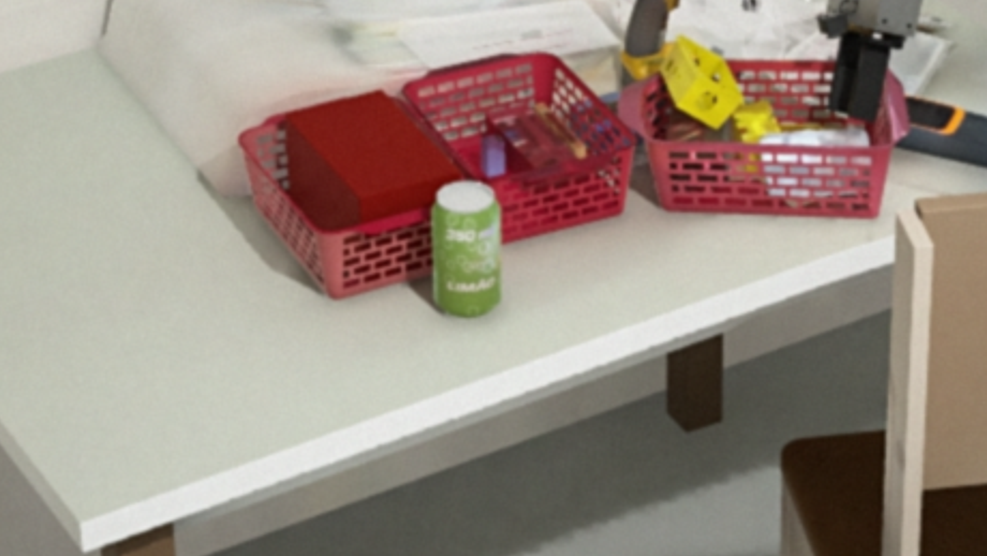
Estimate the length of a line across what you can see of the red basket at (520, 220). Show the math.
Real span ≈ 15.3 cm
Edge pixels: (474, 175), (594, 94)
Apparent span = √((594 − 474)² + (175 − 94)²) = 145 px
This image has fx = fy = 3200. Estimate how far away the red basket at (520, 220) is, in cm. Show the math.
Depth = focal length × real span ÷ apparent span = 3200 × 15.3 ÷ 145 = 337.7 cm
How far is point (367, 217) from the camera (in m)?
3.109
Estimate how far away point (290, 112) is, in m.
3.252
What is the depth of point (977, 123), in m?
3.326
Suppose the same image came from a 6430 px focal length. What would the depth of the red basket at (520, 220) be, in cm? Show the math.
Depth = focal length × real span ÷ apparent span = 6430 × 15.3 ÷ 145 = 678.5 cm
